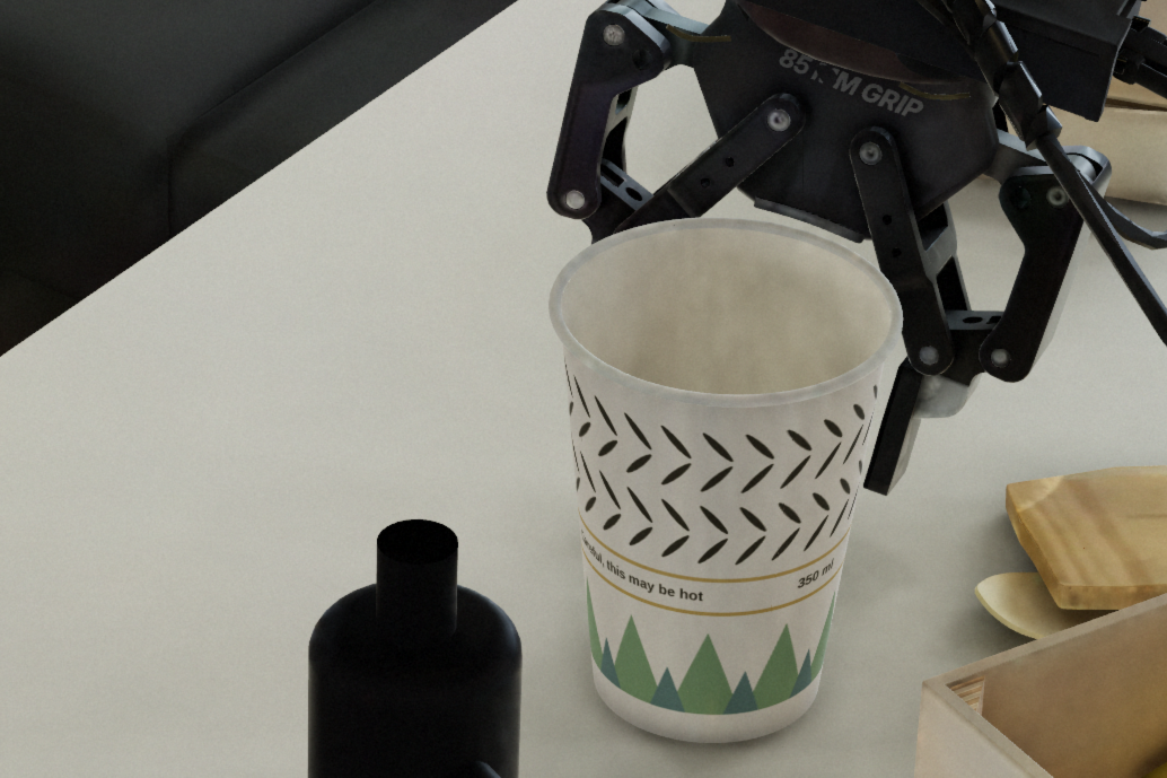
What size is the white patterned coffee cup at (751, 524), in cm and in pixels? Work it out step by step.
Actual size: about 13.3 cm
Edges: (714, 218), (776, 730)
Apparent size = sqrt((776 - 714)^2 + (730 - 218)^2) = 516 px
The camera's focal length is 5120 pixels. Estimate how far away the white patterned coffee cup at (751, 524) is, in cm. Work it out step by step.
Depth = focal length * actual size / apparent size = 5120 * 13.3 / 516 = 132.0 cm
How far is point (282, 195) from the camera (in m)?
1.55
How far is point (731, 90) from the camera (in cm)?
133.4
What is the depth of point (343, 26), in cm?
220.0
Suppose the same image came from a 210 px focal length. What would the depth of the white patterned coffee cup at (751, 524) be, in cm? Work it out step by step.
Depth = focal length * actual size / apparent size = 210 * 13.3 / 516 = 5.4 cm
